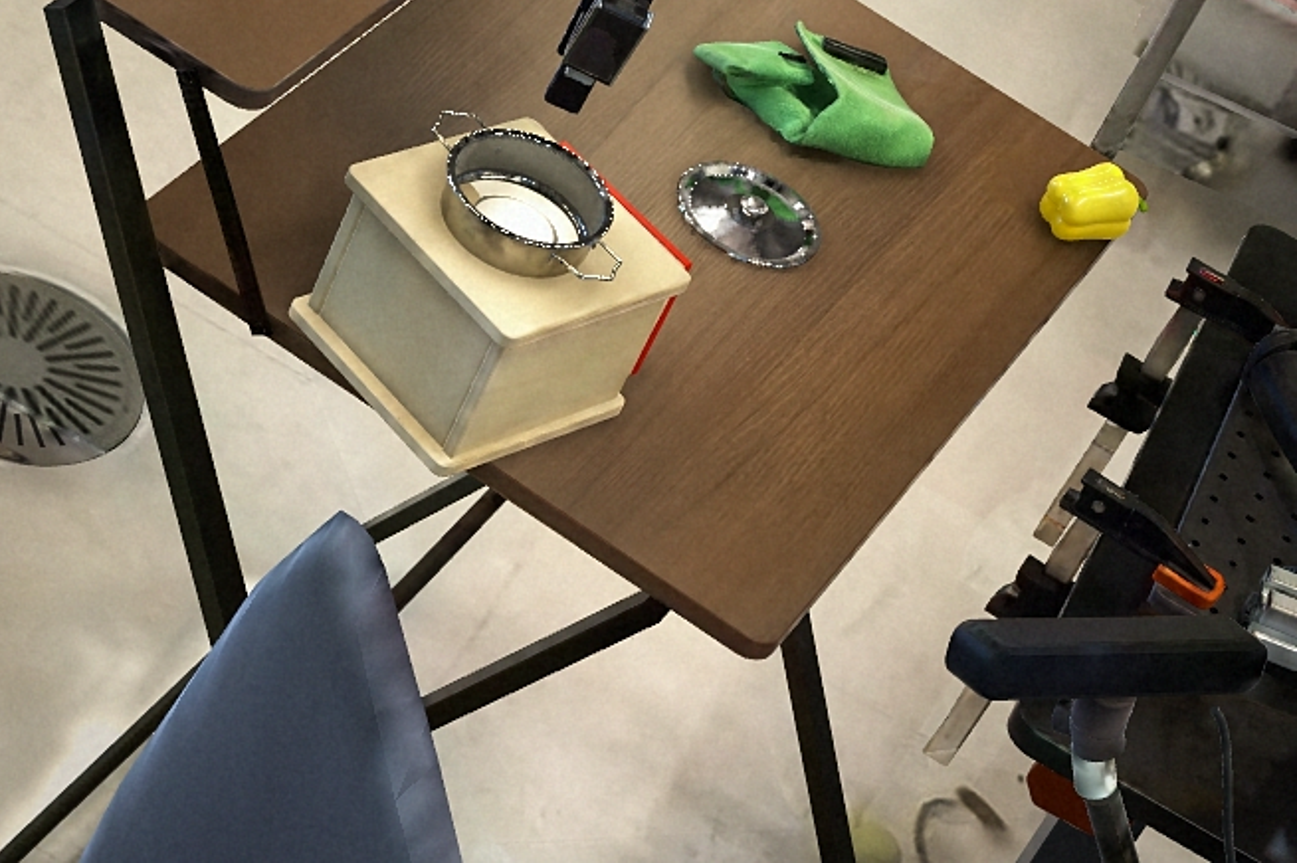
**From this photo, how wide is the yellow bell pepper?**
Approximately 0.06 meters.

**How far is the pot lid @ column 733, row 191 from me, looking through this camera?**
Approximately 2.49 meters.

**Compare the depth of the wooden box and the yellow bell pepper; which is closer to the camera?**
The wooden box.

